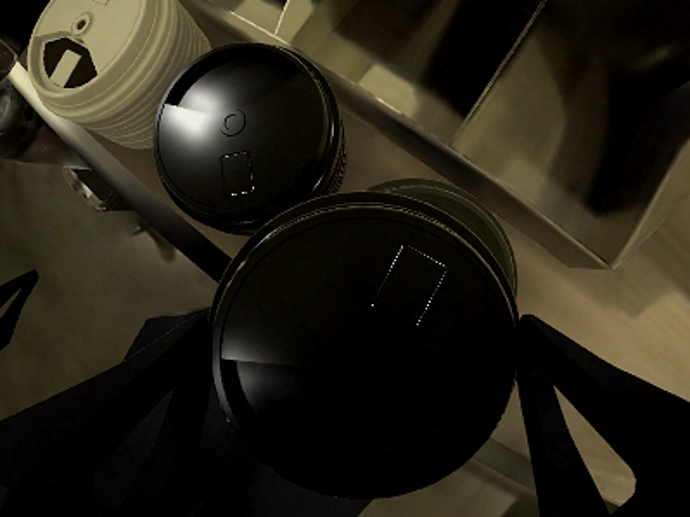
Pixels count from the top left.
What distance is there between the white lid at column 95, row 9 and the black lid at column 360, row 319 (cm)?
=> 19.8 cm
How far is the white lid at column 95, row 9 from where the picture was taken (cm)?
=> 15.8 cm
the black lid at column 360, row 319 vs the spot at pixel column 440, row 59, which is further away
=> the spot at pixel column 440, row 59
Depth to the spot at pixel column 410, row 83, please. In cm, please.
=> 22.8 cm
